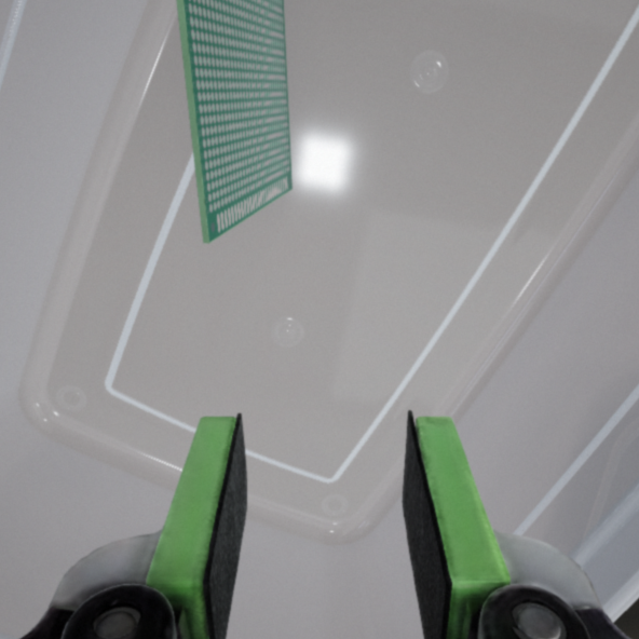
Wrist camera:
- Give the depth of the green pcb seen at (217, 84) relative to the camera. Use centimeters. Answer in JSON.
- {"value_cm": 13.6}
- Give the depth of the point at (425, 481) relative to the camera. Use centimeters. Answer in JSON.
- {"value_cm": 8.5}
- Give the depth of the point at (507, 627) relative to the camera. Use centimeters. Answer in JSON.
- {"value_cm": 6.0}
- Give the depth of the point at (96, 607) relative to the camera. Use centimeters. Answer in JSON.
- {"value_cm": 6.3}
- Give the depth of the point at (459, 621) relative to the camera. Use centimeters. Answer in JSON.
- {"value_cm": 7.2}
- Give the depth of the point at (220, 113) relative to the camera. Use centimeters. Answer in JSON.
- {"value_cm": 13.9}
